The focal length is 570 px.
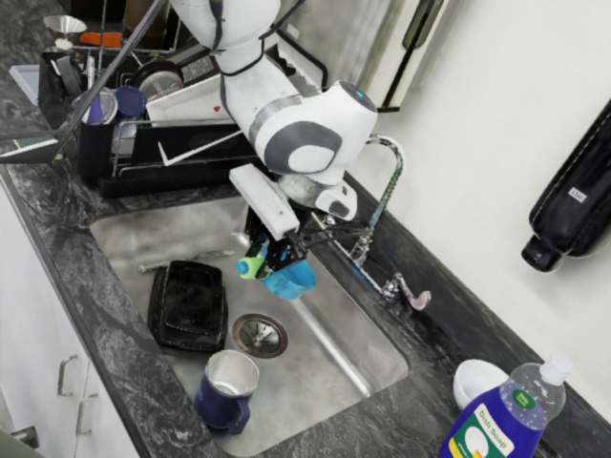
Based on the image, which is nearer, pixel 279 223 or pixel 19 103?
pixel 279 223

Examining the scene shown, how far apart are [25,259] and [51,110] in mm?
287

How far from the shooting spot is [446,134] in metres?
1.038

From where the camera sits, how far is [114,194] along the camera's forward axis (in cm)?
108.1

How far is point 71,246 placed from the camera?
37.88 inches

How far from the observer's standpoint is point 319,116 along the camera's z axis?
73.9cm

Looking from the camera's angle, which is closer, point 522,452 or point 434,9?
point 522,452

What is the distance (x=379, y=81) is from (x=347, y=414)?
0.531 metres

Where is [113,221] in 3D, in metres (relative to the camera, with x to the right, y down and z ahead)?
(-0.365, -0.014, 1.084)

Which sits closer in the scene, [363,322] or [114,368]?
[114,368]

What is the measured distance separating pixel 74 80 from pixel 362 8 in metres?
0.515

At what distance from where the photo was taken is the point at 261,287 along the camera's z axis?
1245 millimetres

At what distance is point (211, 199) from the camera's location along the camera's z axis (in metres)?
1.201

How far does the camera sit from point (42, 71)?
3.594 ft

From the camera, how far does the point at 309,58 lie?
3.167 feet

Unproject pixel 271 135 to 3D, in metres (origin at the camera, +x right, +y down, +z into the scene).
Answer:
(-0.043, -0.117, 0.721)

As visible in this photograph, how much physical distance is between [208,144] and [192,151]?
0.036 metres
